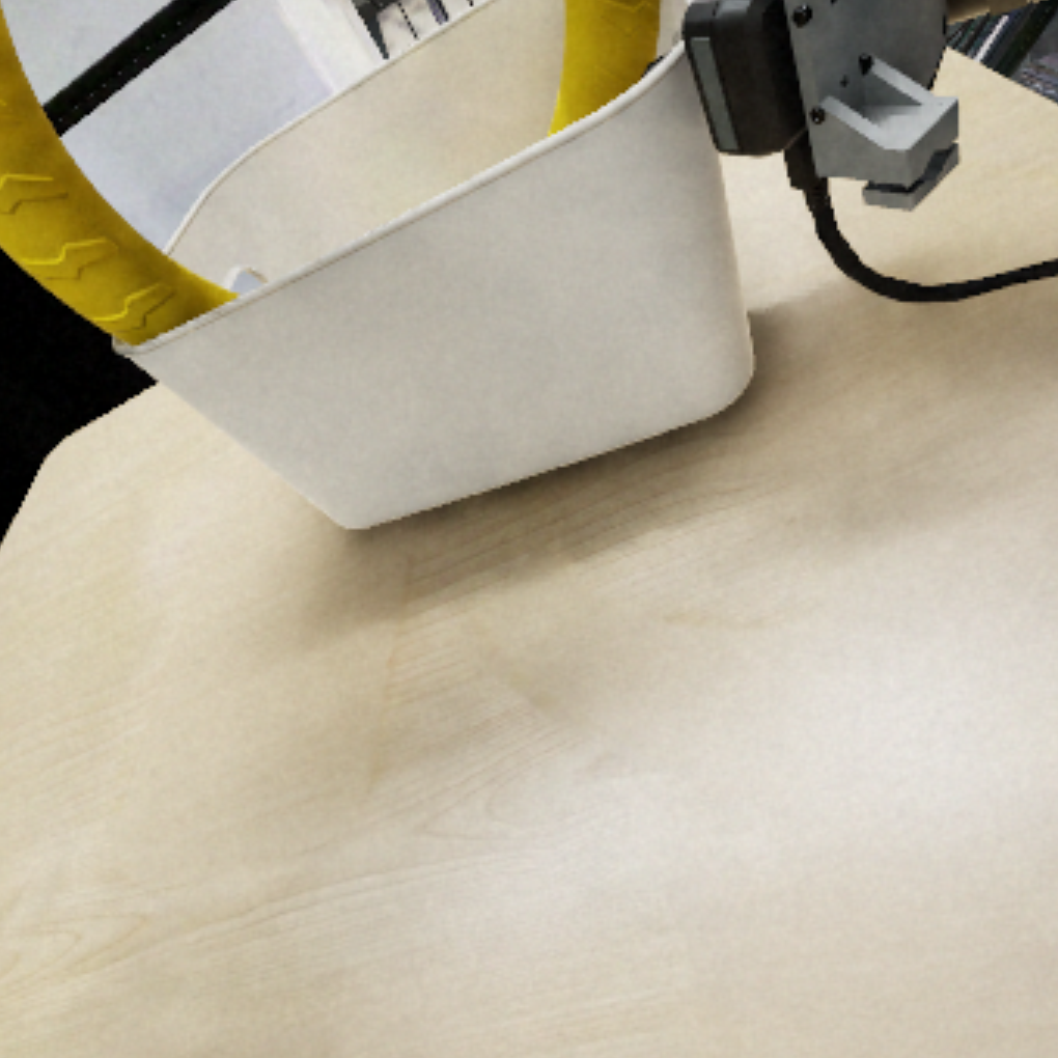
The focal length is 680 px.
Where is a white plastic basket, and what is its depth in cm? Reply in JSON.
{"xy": [437, 325], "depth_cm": 25.8}
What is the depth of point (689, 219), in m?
0.23
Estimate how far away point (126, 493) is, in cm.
55.4
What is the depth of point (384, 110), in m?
0.36
